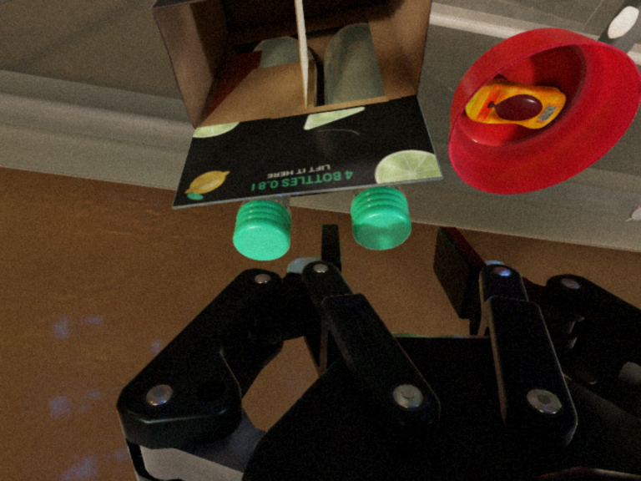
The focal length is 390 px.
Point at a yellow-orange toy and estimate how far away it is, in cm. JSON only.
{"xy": [508, 99], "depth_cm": 28.1}
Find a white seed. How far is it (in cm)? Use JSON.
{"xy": [631, 17], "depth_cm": 25.3}
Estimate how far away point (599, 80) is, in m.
0.277
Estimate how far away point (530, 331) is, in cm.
9.0
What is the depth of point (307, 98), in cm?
19.5
